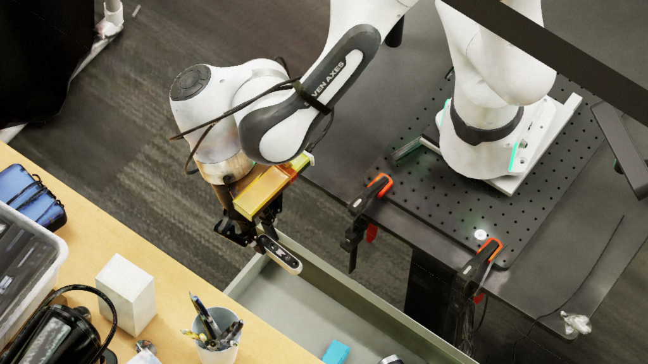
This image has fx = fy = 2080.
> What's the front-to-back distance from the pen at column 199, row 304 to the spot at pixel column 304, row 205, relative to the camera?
It's 1.35 m deeper.
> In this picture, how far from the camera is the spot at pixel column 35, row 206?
About 3.31 m.
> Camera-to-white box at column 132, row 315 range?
Estimated at 3.18 m.
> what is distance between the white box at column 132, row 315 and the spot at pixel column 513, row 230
approx 0.75 m
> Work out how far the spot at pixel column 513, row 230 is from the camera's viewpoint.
It's 3.59 m away.
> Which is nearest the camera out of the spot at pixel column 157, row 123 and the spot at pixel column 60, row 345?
The spot at pixel column 60, row 345, I think.
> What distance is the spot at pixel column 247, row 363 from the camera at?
Looks like 3.23 m.
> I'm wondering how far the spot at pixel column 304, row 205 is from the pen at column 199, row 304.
They're about 1.36 m apart.
